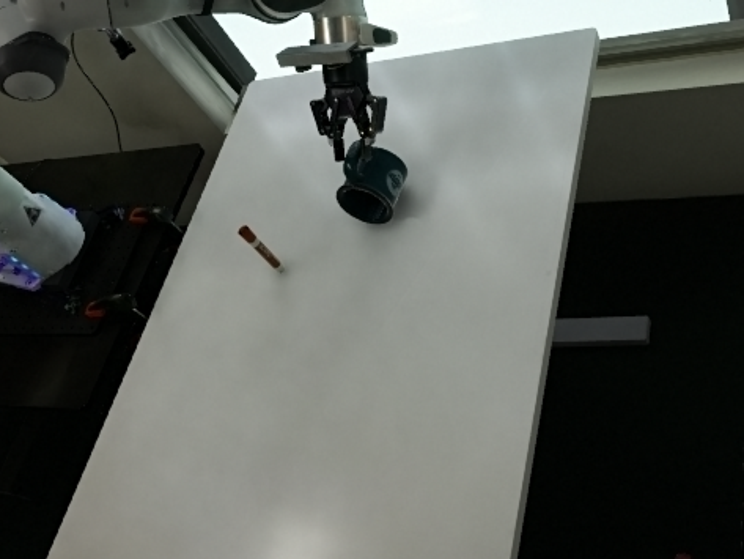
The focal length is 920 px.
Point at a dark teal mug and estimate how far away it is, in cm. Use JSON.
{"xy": [383, 183], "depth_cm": 155.5}
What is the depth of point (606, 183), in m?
2.296
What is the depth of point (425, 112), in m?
1.724
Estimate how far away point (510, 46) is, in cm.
173.4
